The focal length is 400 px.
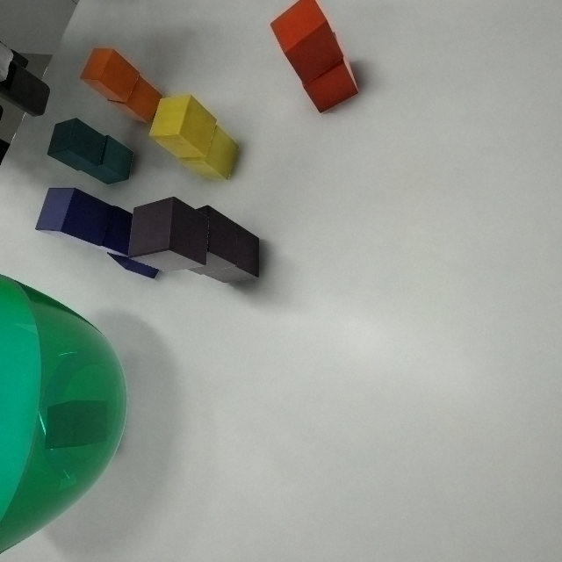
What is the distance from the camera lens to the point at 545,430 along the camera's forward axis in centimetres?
15.8

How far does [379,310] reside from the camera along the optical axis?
0.660 ft

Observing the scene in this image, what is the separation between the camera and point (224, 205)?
26.8 centimetres

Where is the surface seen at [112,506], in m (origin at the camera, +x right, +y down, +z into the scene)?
(-0.104, 0.139, 0.250)

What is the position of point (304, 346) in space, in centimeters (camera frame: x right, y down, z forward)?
(1.2, 3.5, 21.6)

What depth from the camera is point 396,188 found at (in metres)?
0.213

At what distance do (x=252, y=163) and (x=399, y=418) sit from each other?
0.582 ft

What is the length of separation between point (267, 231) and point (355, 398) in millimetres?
110

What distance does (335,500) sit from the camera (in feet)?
0.618

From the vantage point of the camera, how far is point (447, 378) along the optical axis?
7.06 inches

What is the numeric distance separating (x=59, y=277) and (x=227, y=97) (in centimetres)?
20.0

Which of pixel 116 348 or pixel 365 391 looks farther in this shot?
pixel 116 348

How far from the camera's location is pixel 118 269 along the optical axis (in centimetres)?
30.3

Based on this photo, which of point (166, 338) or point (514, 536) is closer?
point (514, 536)

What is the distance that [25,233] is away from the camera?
0.379 meters

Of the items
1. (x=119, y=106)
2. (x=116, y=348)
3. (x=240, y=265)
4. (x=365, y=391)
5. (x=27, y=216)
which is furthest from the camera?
(x=27, y=216)

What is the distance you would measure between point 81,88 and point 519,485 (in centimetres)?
46.3
